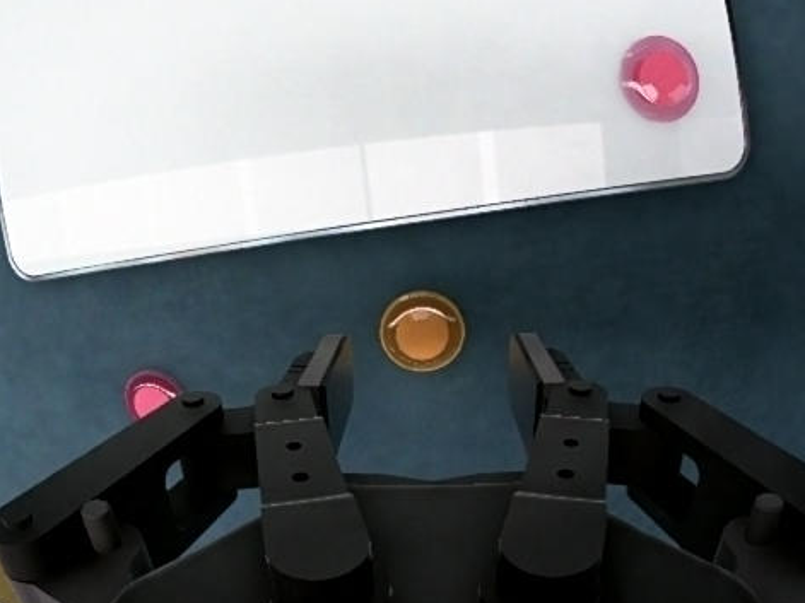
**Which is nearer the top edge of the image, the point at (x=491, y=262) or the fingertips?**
The point at (x=491, y=262).

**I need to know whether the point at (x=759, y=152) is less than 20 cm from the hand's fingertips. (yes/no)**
Yes.

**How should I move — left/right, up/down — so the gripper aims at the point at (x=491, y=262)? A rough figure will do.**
Right 2 cm, then up 2 cm.

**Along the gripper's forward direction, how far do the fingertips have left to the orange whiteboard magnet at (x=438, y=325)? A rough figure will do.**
About 4 cm.

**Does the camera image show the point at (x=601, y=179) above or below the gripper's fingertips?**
Above.

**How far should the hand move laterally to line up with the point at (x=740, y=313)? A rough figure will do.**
Right 13 cm.

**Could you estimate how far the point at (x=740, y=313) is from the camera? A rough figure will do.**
About 20 cm.

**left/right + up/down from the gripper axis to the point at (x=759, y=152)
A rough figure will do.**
Right 13 cm, then up 6 cm.

